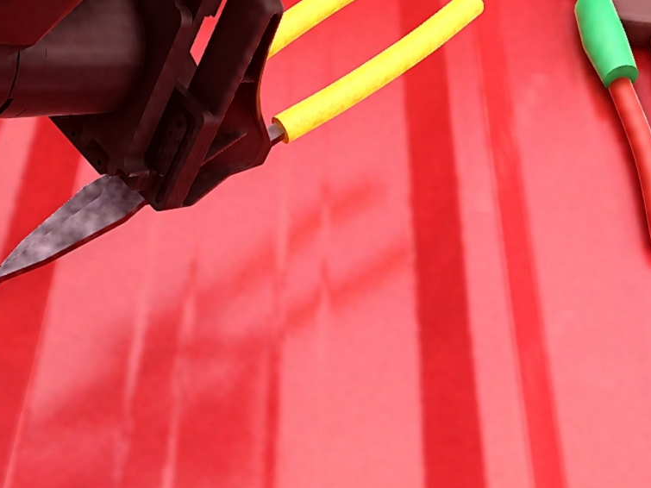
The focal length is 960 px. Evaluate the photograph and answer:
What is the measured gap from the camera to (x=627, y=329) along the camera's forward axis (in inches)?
20.45

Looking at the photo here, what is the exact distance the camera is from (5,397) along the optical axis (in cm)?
46.1

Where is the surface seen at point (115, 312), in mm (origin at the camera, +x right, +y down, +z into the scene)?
(-111, 36, 506)

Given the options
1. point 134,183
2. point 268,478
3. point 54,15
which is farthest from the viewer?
point 268,478

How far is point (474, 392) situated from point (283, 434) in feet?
0.31

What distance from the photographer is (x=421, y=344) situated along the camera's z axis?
1.648 ft

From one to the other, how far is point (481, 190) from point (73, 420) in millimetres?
250

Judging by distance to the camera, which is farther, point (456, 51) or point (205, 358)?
point (456, 51)

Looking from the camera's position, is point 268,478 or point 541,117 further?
point 541,117

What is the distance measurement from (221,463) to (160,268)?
121 mm

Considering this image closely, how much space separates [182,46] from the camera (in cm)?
35.8

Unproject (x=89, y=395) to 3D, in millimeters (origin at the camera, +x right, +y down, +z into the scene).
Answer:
(-118, 75, 475)

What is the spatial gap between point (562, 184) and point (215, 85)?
0.910ft

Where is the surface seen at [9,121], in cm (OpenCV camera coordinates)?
(-18.3, -7.1, 54.9)

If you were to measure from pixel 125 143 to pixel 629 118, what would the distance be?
34.9 centimetres

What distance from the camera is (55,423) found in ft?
1.52

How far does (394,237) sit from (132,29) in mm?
233

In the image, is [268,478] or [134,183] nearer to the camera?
[134,183]

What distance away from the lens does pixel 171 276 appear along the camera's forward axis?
523 millimetres

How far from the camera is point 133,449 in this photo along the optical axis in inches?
18.04

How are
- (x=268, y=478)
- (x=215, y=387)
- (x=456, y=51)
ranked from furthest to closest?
(x=456, y=51) > (x=215, y=387) > (x=268, y=478)

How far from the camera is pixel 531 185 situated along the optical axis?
0.58 metres

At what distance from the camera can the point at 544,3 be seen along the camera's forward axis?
0.69 meters
